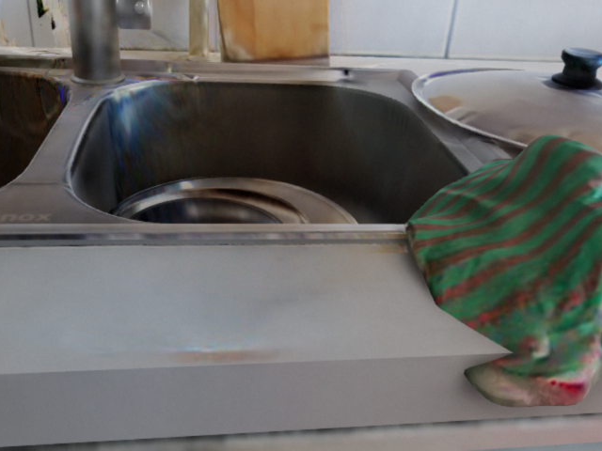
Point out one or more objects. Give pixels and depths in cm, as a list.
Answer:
- green striped cloth (545, 262): 30.6 cm

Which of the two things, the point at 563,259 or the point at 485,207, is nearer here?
the point at 563,259

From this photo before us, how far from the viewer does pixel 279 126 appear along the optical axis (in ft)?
2.224

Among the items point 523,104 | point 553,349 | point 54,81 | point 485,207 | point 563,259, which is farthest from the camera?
point 54,81

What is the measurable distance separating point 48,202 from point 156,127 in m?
0.282

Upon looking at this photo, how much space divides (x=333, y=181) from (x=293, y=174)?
46mm

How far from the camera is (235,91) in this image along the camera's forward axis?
2.151ft

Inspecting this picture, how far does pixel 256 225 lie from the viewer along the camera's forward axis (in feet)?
1.186

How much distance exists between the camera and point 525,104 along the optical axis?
0.550 metres

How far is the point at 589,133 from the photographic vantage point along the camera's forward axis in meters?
0.512

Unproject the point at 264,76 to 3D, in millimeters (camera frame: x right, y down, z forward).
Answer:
(-39, -162, 684)

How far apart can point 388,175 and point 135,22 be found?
0.957ft

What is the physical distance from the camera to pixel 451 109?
0.567m

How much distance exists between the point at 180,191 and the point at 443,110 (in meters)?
0.246

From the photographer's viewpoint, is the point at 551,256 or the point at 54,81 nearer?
the point at 551,256

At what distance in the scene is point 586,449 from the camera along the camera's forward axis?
1.200 feet

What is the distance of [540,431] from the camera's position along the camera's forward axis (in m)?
0.334

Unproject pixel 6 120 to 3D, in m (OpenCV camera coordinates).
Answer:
(-0.310, -0.110, 0.654)
